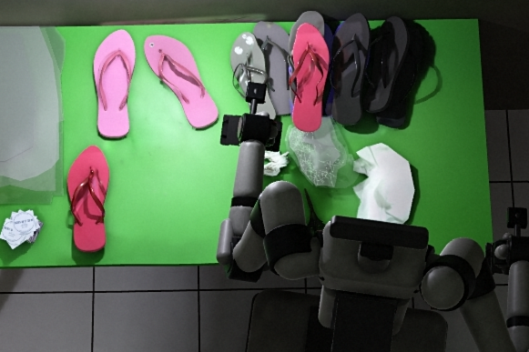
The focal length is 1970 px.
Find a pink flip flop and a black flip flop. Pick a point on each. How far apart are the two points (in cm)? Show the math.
Pink flip flop: pixel (305, 63), depth ~ 442.9 cm
Black flip flop: pixel (391, 55), depth ~ 448.5 cm
Offset across the image ~ 19.8 cm
Depth offset = 448.5 - 442.9 = 5.6 cm
Straight-line distance = sqrt(offset across the image**2 + depth offset**2) = sqrt(19.8**2 + 5.6**2) = 20.6 cm
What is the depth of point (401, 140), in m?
4.452
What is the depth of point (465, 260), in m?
3.707
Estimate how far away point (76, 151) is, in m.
4.441
